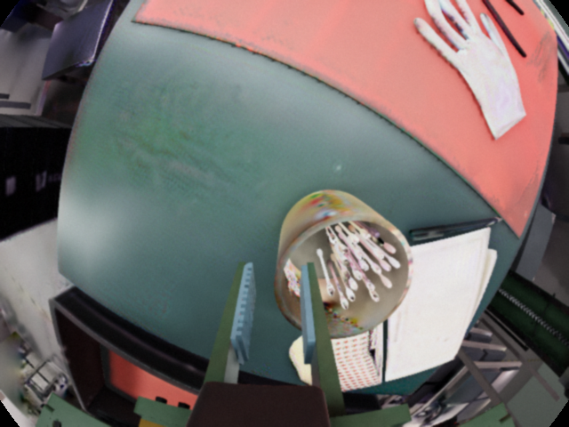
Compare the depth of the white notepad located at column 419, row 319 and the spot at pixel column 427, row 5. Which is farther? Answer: white notepad located at column 419, row 319
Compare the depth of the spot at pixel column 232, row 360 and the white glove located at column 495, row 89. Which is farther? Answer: white glove located at column 495, row 89
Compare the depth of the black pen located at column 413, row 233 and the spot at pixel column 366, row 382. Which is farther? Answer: spot at pixel column 366, row 382
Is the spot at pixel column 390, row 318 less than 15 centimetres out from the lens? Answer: Nope
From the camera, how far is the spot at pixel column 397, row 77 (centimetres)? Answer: 16.2
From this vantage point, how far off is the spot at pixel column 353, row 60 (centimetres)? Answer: 15.9
